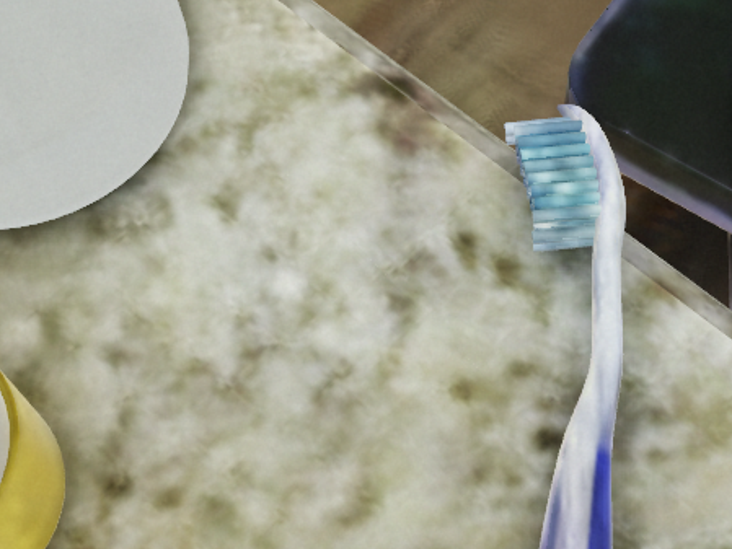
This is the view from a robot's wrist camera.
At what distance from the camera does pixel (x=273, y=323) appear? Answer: around 0.20 m
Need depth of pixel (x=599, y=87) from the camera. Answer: around 0.36 m
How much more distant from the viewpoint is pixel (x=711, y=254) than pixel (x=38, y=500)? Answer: around 1.04 m
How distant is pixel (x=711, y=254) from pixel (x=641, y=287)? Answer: around 1.07 m
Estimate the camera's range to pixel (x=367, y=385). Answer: around 0.19 m
